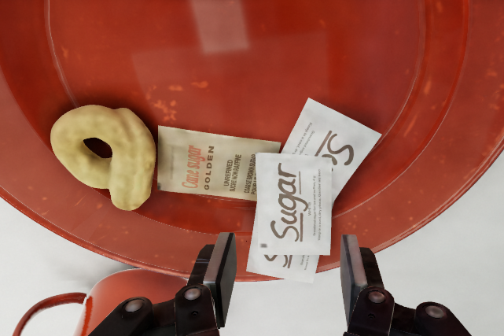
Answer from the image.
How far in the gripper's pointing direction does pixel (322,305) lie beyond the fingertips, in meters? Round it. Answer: About 0.08 meters along the axis.
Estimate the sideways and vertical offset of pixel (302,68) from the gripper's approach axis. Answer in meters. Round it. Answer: The alignment correction needed for pixel (302,68) in the gripper frame is 0.01 meters to the right and 0.08 meters up.
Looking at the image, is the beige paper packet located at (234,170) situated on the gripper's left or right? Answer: Left for the beige paper packet located at (234,170).
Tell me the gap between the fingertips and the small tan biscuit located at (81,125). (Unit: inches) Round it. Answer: Something like 4 inches.
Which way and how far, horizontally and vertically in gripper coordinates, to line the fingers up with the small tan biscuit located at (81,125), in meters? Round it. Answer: Go 0.09 meters to the left and 0.06 meters up.
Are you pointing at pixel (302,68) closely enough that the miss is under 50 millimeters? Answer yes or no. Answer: no
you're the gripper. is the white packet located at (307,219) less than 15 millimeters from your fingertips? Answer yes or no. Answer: no
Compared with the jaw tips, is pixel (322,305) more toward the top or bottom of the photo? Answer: Pixel (322,305) is closer to the bottom edge than the jaw tips.
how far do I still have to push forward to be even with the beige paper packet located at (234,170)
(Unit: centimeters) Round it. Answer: 4 centimeters along the approach axis.
